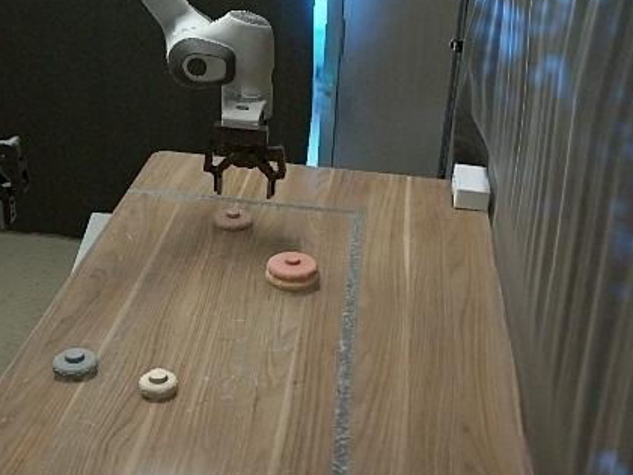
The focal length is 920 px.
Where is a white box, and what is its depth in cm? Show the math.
Position in the image: (472, 195)
Opposite edges: (452, 187), (489, 187)
Apparent size = 489 - 452 = 37 px
Real size: about 7.8 cm
Depth = focal length * real size / apparent size = 920 * 7.8 / 37 = 193.9 cm
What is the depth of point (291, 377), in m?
1.359
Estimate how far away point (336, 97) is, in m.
3.228
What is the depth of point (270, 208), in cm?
184.9
